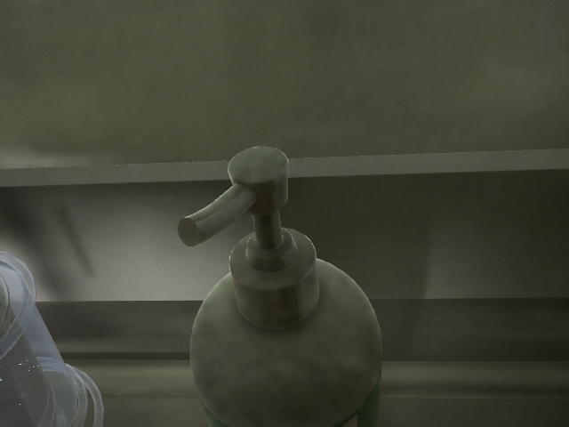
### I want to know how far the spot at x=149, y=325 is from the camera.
395 mm.

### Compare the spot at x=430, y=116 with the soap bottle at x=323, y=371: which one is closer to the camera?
The soap bottle at x=323, y=371.

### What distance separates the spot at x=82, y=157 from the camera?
353 mm.

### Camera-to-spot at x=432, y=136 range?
325 mm.

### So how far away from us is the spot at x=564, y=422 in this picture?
318 mm.

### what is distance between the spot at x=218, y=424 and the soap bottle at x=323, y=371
52 mm.

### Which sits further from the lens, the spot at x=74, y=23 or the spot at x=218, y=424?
The spot at x=74, y=23.

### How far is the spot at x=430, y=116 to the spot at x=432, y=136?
13 mm.

